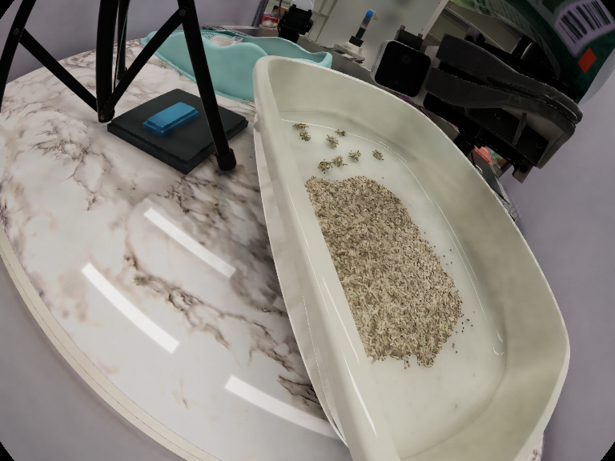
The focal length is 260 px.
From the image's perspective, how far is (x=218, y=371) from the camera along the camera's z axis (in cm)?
14.1

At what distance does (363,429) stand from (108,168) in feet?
0.92

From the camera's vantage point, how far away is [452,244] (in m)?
0.33

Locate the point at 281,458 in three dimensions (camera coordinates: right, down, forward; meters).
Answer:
(-0.017, 0.145, 0.118)

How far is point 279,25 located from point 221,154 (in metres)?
0.62

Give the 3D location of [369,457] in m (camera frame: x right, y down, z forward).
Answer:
(0.021, 0.078, 0.062)

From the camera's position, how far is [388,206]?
30.7cm

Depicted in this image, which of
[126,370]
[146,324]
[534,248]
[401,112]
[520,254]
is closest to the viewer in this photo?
[126,370]

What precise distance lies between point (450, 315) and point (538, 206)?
622mm

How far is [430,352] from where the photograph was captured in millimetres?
207

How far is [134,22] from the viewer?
40.4cm

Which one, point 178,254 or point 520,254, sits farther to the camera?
point 520,254

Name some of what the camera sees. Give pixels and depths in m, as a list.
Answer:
- black tripod stand (225, 163): 0.239 m

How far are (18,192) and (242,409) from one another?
0.913ft

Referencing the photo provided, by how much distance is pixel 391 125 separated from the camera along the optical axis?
40.9 centimetres

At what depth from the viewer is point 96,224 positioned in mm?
160

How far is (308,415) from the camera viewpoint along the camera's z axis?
0.470 ft

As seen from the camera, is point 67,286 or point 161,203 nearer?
point 67,286
